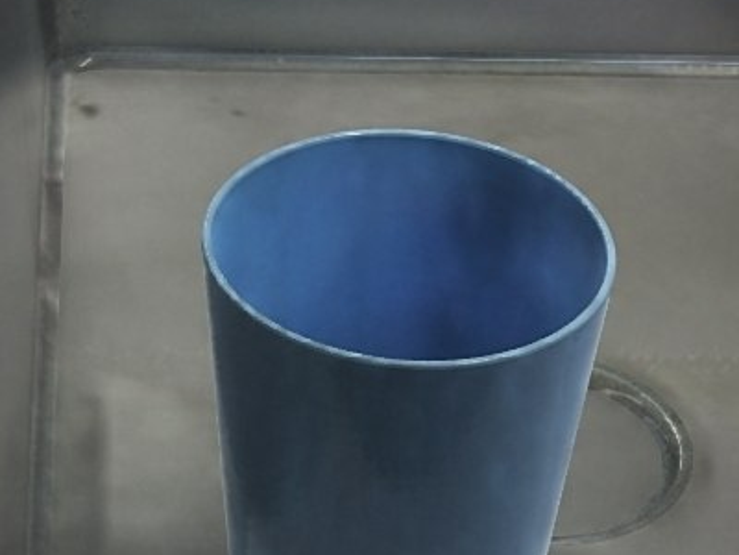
1. the spot at pixel (124, 74) further than 20 cm from cam
Write 1 for yes and 0 for no.
1
2. Let me know whether the spot at pixel (316, 84) is farther from the camera than 120 cm. Write 1 for yes and 0 for no.
0
3. Is the spot at pixel (305, 287) located more distant from the camera compared to the spot at pixel (187, 243)? Write 1 for yes and 0 for no.
0
4. What distance separates the blue cup located at (392, 498) from the spot at pixel (281, 167)? No need to be exact. Answer in a sentence.
The 3D distance between the blue cup located at (392, 498) and the spot at pixel (281, 167) comes to 5 cm.
